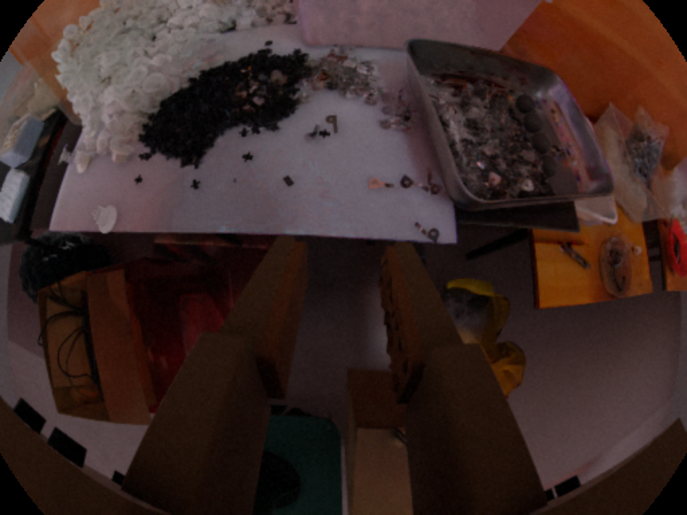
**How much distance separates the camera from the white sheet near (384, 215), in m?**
Somewhere near 0.227 m.

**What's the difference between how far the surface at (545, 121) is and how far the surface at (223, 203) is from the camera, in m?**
About 0.036 m further away.

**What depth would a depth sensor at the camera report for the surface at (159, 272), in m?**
It's about 0.613 m away.

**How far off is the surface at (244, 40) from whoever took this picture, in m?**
I'd say 0.275 m.

